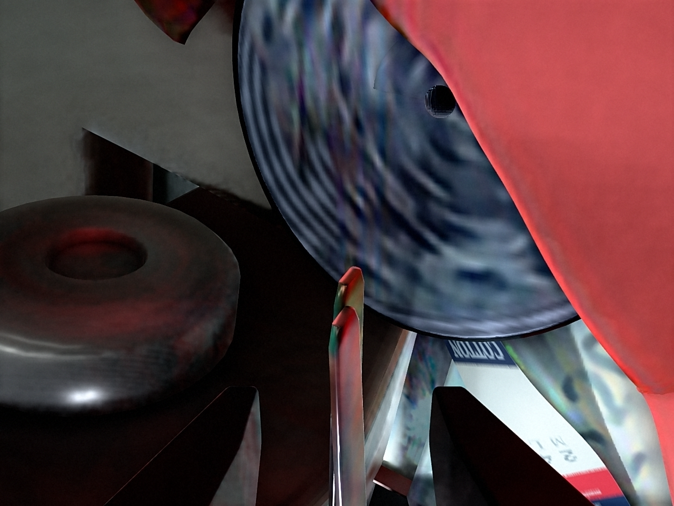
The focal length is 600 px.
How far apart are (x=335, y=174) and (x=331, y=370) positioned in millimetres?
58

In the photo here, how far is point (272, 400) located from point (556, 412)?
7.1cm

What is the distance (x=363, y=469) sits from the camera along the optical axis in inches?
3.94

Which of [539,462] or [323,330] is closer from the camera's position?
[539,462]

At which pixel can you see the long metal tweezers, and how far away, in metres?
(350, 458), 0.093 metres

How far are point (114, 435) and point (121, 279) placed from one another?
0.111 ft

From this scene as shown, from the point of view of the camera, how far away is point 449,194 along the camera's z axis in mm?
117

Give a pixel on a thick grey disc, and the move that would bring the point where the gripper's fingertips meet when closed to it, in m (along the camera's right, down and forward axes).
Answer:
[94, 269], offset (-0.058, -0.020, 0.056)

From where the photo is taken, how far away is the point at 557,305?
0.374 ft

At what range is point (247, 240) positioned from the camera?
207mm

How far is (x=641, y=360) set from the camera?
10.6 cm

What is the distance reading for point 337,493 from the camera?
3.70 inches

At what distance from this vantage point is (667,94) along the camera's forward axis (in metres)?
0.091

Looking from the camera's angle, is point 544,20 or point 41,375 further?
point 41,375

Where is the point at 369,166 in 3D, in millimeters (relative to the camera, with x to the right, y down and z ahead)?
(7, -18, 123)

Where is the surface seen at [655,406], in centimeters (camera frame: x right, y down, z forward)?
(7.1, 3.4, 13.4)

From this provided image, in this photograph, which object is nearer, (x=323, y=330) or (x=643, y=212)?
(x=643, y=212)

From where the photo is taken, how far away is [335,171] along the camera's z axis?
5.01 inches

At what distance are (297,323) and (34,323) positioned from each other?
0.251 feet
